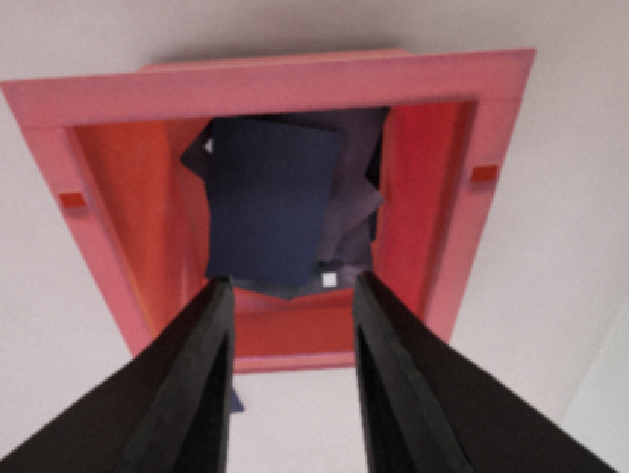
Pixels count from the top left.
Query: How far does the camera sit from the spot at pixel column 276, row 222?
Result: Close to 17.7 cm.
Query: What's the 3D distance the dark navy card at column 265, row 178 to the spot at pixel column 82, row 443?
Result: Around 13.2 cm, point to point.
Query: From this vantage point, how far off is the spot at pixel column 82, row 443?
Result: Around 4.3 cm.
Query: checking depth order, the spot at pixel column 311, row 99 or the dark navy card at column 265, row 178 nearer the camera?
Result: The spot at pixel column 311, row 99 is closer to the camera.
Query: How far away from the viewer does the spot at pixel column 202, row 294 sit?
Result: Estimated at 8.6 cm.
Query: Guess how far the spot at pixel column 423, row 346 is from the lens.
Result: About 6.3 cm from the camera.
